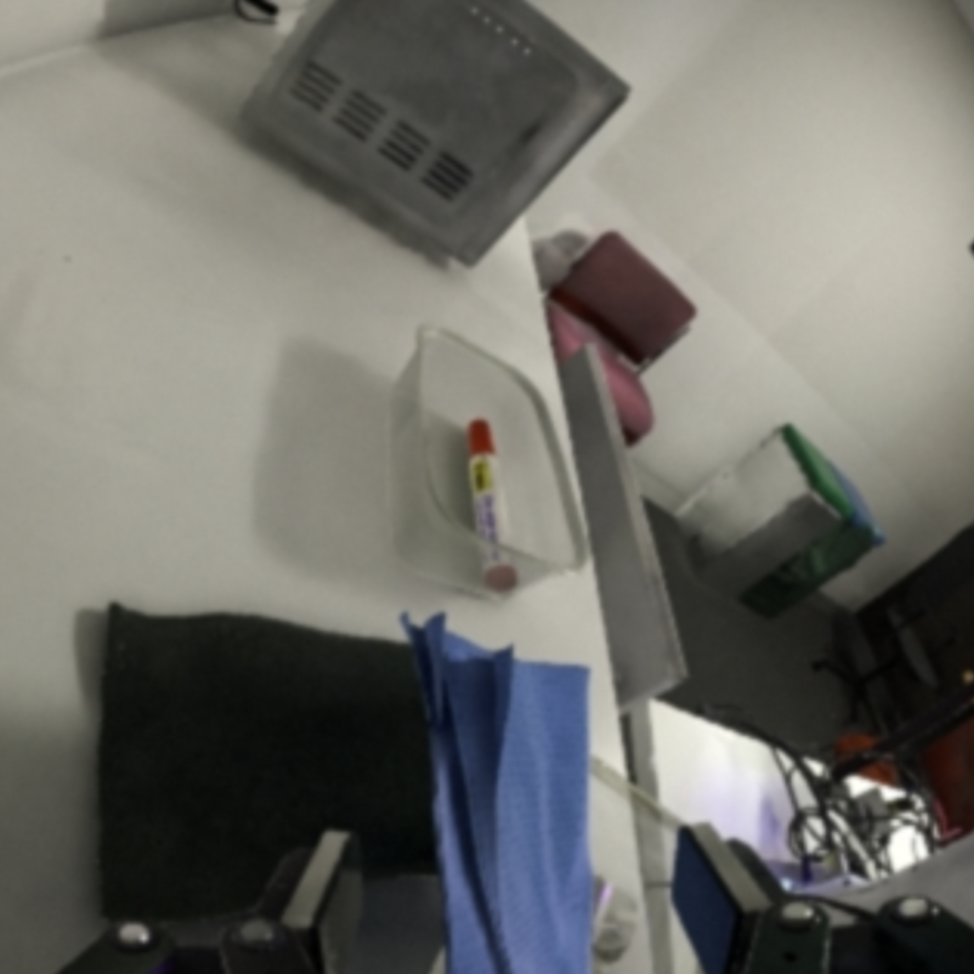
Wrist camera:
- Sideways move to line up with the surface at (137, 626), please. In centimeters, please. No need to be exact. Use signs: + is right.
= -13
- Sideways move to line up with the clear container located at (418, 530), please. In centimeters, please. No need to be exact. Use signs: + is right.
= -4
- Sideways move to line up with the surface at (384, 944), please. In centimeters, please. No need to be exact. Use signs: + is right.
= -4
- Sideways move to line up with the surface at (57, 709), please. In centimeters, please. No need to be exact. Use signs: + is right.
= -15
- After a 2.4 centimeters push forward along its pointing axis, is the end effector still shy of the blue towel located at (530, 929)? Return a boolean.
= true
- How far away does the marker located at (483, 493) sit from the point where this was shot, in centimeters? No need to be exact.
= 40
- How much should the claw move across and up or down to aim at the blue towel located at (530, 929), in centimeters? No need to be exact. Positive means right and down.
= 1, 5
- How far in front of the end effector tip, along its axis, is the clear container located at (418, 530), in centimeters? No need to be exact.
= 19
